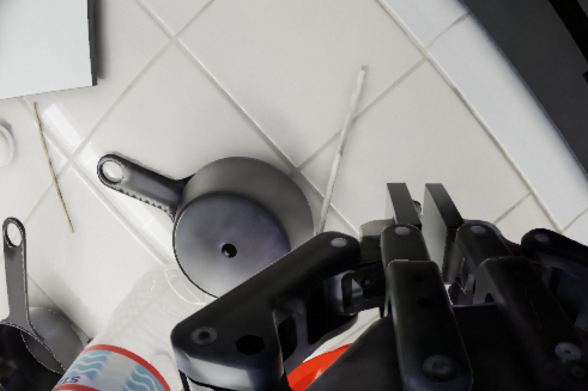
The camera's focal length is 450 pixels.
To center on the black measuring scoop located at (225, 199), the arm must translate left.
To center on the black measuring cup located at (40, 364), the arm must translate left.
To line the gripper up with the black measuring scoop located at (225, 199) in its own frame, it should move 0.089 m to the left and 0.024 m down.
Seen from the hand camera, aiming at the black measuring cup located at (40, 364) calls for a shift down.
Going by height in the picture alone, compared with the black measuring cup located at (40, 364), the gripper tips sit higher.
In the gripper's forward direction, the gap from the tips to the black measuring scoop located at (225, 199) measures 0.062 m.
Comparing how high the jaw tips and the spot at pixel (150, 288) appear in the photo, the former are higher.
